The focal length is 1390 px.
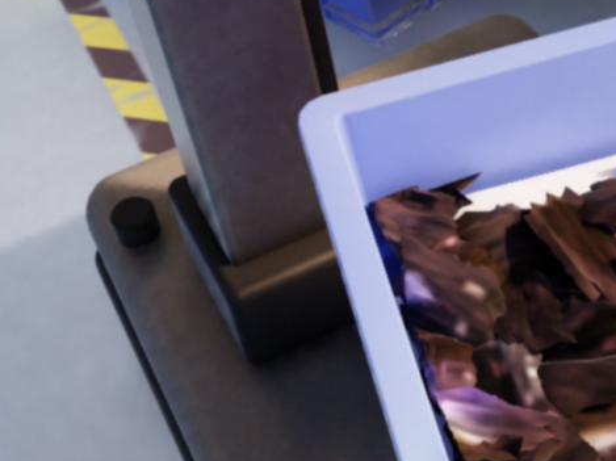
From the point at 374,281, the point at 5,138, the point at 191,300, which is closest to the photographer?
the point at 374,281

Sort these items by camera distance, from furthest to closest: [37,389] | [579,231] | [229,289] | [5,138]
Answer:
[5,138] → [37,389] → [229,289] → [579,231]

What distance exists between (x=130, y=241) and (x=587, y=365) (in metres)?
0.616

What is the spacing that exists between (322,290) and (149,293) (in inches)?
7.30

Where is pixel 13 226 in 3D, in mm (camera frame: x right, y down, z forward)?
(-334, -4, 1581)

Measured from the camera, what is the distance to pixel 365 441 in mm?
1026

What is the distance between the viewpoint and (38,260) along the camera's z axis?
5.031 ft

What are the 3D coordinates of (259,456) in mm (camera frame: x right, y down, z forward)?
(-36, 168, 1034)

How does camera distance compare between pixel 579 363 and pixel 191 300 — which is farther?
pixel 191 300

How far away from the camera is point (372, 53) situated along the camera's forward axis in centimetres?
168.0

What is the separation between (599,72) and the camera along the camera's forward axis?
736 millimetres

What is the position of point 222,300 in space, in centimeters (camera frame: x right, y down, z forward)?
(-6.6, 5.4, 107.2)

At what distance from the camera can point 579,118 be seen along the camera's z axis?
75.4cm

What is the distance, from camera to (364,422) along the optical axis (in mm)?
1038

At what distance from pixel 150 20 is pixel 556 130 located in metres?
0.293

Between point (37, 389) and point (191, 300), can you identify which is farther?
point (37, 389)

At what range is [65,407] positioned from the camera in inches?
54.20

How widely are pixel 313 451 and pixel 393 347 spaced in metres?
0.433

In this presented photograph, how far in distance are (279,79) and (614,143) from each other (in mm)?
274

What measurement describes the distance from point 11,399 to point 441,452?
2.962 feet

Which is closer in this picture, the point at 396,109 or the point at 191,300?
the point at 396,109

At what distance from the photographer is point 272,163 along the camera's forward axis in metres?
1.006

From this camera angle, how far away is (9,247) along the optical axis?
5.110 feet
